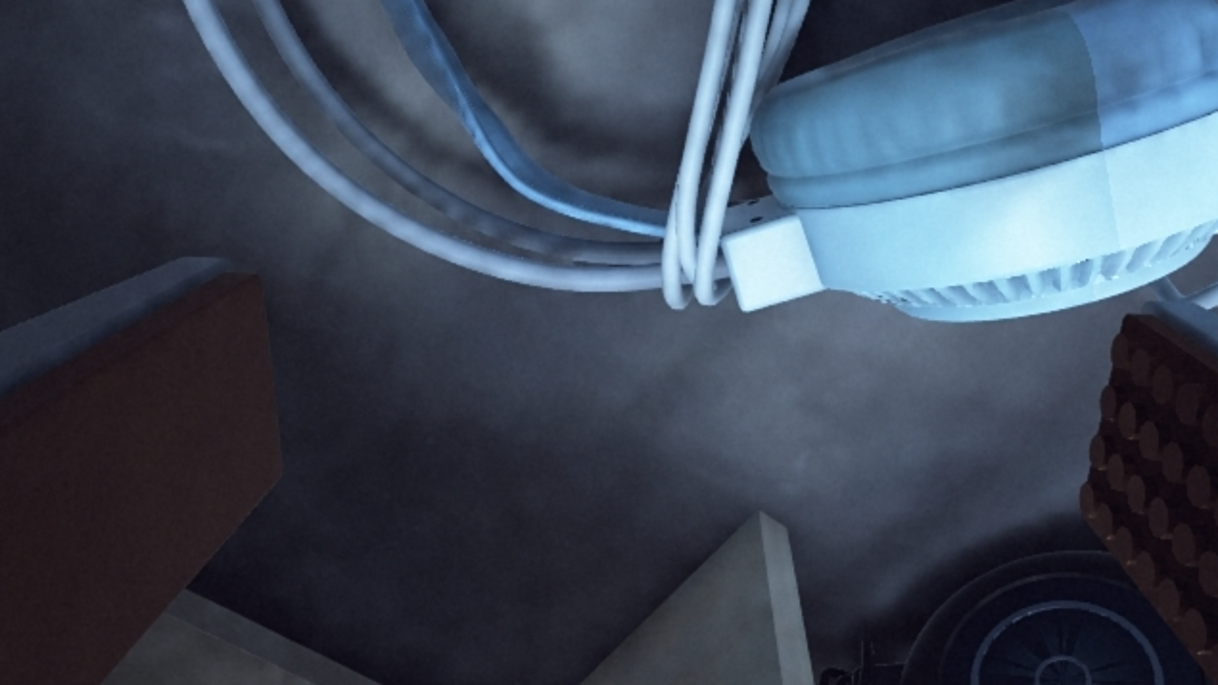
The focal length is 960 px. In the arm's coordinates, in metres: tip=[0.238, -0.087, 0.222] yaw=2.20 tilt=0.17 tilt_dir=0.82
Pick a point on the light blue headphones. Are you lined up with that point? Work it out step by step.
Light blue headphones: at (902, 165)
Spot straight below the gripper: (667, 36)
Offset right in the picture ≈ 0.039 m
Offset up in the picture ≈ -0.001 m
Picture right, in the arm's axes = (cos(yaw), sin(yaw)) = (cos(2.20), sin(2.20)) = (-0.589, 0.808)
Picture up, in the arm's axes = (-sin(yaw), cos(yaw)) = (-0.808, -0.589)
Move = offset right · picture right + offset up · picture up = 0.039 · (-0.589, 0.808) + (-0.001) · (-0.808, -0.589) = (-0.022, 0.032) m
New position = tip + move = (0.238, -0.087) + (-0.022, 0.032) = (0.216, -0.055) m
Length of the move = √((-0.022)² + 0.032²) = 0.039 m
Lined up (within 0.02 m)? 0.039 ≥ 0.02, so no
